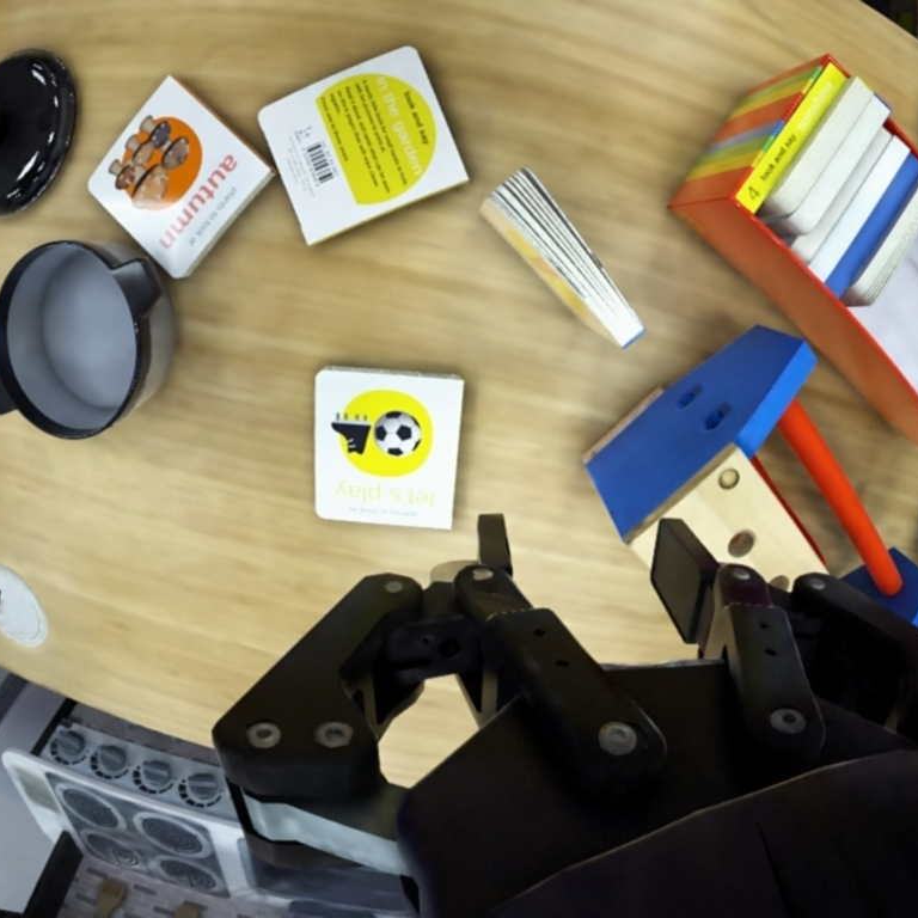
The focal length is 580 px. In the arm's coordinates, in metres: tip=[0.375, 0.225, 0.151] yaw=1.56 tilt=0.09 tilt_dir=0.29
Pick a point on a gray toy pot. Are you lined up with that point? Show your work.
Gray toy pot: pixel (90, 312)
Going straight down, the gripper lands at: (518, 381)
Error right in the image ~ -0.293 m
Error up in the image ~ 0.047 m
Image right, in the arm's axes = (cos(yaw), sin(yaw)) = (cos(1.56), sin(1.56)) = (0.011, 1.000)
Image up, in the arm's axes = (-sin(yaw), cos(yaw)) = (-1.000, 0.011)
Move = error right * image right + error up * image up = -0.293 * (0.011, 1.000) + 0.047 * (-1.000, 0.011) = (-0.050, -0.292) m
New position = tip + move = (0.375, 0.225) + (-0.050, -0.292) = (0.325, -0.067) m
Length of the move = sqrt((-0.050)**2 + (-0.292)**2) = 0.296 m
Lined up (within 0.02 m)? 0.296 >= 0.02, so no
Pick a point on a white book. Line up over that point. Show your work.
White book: pixel (544, 224)
Going straight down, the gripper lands at: (518, 381)
Error right in the image ~ -0.004 m
Error up in the image ~ 0.094 m
Image right, in the arm's axes = (cos(yaw), sin(yaw)) = (cos(1.56), sin(1.56)) = (0.011, 1.000)
Image up, in the arm's axes = (-sin(yaw), cos(yaw)) = (-1.000, 0.011)
Move = error right * image right + error up * image up = -0.004 * (0.011, 1.000) + 0.094 * (-1.000, 0.011) = (-0.094, -0.003) m
New position = tip + move = (0.375, 0.225) + (-0.094, -0.003) = (0.281, 0.222) m
Length of the move = sqrt((-0.094)**2 + (-0.003)**2) = 0.094 m
Already lined up (within 0.02 m)? 0.094 >= 0.02, so no
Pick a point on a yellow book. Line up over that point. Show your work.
Yellow book: pixel (812, 102)
Going straight down, the gripper lands at: (518, 381)
Error right in the image ~ 0.127 m
Error up in the image ~ 0.175 m
Image right, in the arm's axes = (cos(yaw), sin(yaw)) = (cos(1.56), sin(1.56)) = (0.011, 1.000)
Image up, in the arm's axes = (-sin(yaw), cos(yaw)) = (-1.000, 0.011)
Move = error right * image right + error up * image up = 0.127 * (0.011, 1.000) + 0.175 * (-1.000, 0.011) = (-0.174, 0.129) m
New position = tip + move = (0.375, 0.225) + (-0.174, 0.129) = (0.201, 0.354) m
Length of the move = sqrt((-0.174)**2 + 0.129**2) = 0.217 m
Already lined up (within 0.02 m)? 0.217 >= 0.02, so no
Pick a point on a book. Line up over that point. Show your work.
Book: pixel (848, 99)
Going straight down, the gripper lands at: (518, 381)
Error right in the image ~ 0.142 m
Error up in the image ~ 0.180 m
Image right, in the arm's axes = (cos(yaw), sin(yaw)) = (cos(1.56), sin(1.56)) = (0.011, 1.000)
Image up, in the arm's axes = (-sin(yaw), cos(yaw)) = (-1.000, 0.011)
Move = error right * image right + error up * image up = 0.142 * (0.011, 1.000) + 0.180 * (-1.000, 0.011) = (-0.178, 0.144) m
New position = tip + move = (0.375, 0.225) + (-0.178, 0.144) = (0.197, 0.369) m
Length of the move = sqrt((-0.178)**2 + 0.144**2) = 0.229 m
Already lined up (within 0.02 m)? 0.229 >= 0.02, so no
